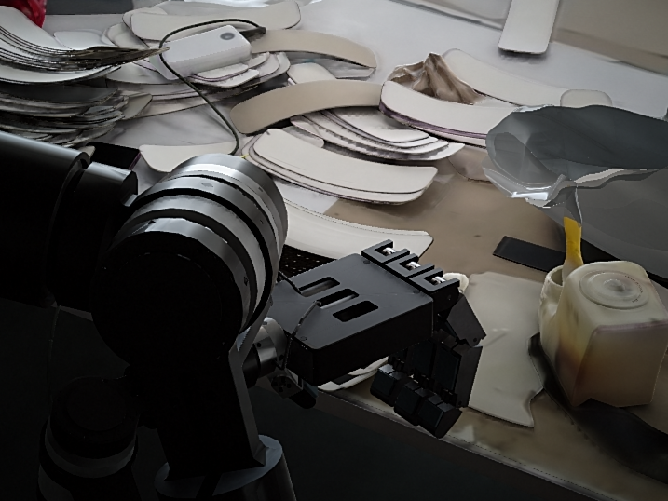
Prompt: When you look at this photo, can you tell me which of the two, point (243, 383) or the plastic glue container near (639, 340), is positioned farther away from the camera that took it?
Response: the plastic glue container near (639, 340)

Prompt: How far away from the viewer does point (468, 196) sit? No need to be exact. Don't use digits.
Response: seven feet

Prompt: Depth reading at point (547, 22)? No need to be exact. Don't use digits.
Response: eight feet

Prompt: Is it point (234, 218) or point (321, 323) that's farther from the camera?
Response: point (321, 323)

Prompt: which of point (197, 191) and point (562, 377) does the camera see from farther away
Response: point (562, 377)

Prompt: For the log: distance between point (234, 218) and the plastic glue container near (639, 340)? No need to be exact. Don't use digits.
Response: three feet

